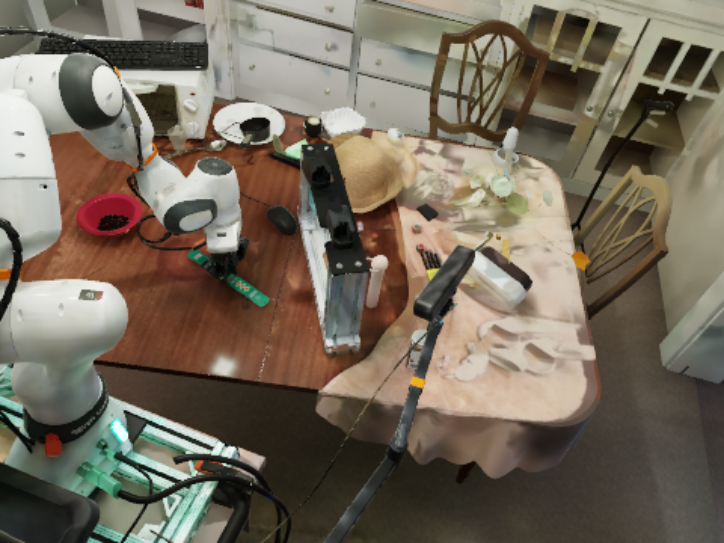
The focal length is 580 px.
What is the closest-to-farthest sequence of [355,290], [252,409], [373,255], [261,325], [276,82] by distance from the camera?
1. [355,290]
2. [261,325]
3. [373,255]
4. [252,409]
5. [276,82]

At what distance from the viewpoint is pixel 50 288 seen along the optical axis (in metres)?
0.80

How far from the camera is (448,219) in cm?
171.4

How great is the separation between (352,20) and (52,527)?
97.42 inches

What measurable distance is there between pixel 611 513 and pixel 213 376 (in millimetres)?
1487

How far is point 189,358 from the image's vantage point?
4.344 ft

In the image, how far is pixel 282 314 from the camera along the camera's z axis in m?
1.43

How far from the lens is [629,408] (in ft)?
7.38

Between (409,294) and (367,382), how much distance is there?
288 millimetres

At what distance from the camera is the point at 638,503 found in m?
2.00

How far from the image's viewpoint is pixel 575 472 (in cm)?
204.9

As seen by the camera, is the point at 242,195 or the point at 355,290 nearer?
the point at 355,290

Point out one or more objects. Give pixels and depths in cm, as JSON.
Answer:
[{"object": "pale cylindrical stick", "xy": [379, 263], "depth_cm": 134.3}, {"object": "paper flowers", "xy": [515, 201], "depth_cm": 178.8}, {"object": "green packet", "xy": [240, 284], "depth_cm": 146.0}, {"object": "headset", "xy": [487, 269], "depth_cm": 147.6}, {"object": "red bowl", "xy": [86, 211], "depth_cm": 152.3}]

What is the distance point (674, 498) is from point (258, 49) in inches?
107.25

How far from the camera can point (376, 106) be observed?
3048 mm

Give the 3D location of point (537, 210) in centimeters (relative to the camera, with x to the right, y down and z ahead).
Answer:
(54.8, -19.0, 178.8)

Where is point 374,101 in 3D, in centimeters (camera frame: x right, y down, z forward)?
(6.8, -88.4, 303.0)

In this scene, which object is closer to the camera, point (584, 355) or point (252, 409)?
point (584, 355)
